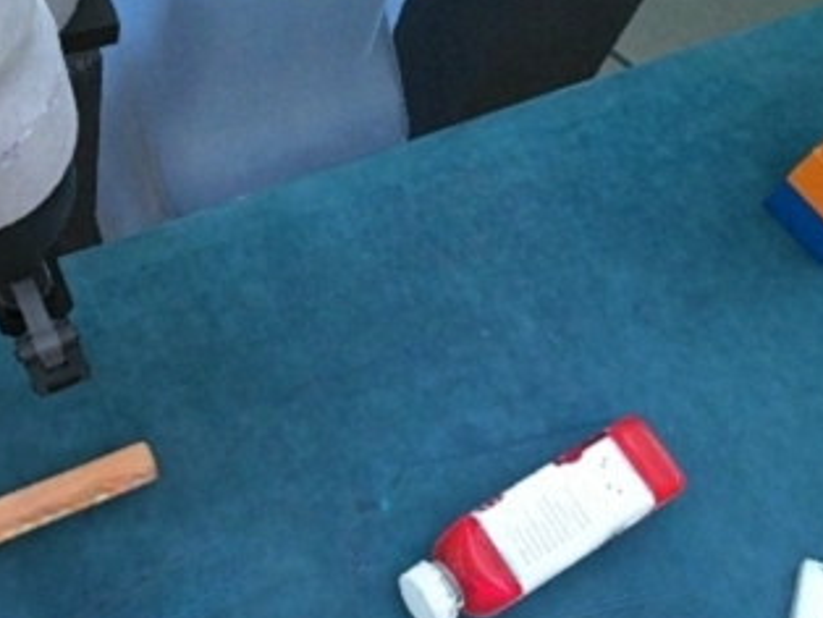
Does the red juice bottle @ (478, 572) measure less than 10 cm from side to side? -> Yep.
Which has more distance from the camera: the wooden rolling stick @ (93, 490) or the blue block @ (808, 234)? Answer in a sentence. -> Ranking the blue block @ (808, 234) and the wooden rolling stick @ (93, 490) by depth, the farther comes out as the blue block.
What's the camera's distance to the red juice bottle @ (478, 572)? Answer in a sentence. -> The red juice bottle @ (478, 572) sits 84.3 cm from the camera.
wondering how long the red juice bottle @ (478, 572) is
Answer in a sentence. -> The actual length of the red juice bottle @ (478, 572) is close to 16.9 cm.
